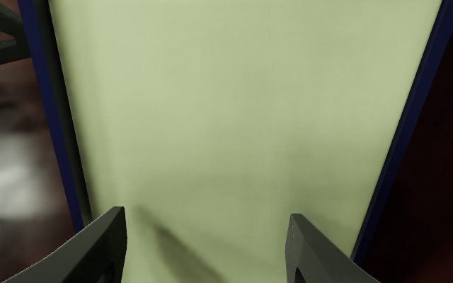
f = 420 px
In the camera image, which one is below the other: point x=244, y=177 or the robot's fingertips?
the robot's fingertips
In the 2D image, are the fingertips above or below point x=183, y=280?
above
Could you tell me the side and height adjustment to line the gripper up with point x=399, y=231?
9.5 cm right; 6.9 cm down
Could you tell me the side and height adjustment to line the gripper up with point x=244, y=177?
1.0 cm right; 1.3 cm up
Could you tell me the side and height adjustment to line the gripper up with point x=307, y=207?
2.9 cm right; 0.1 cm up
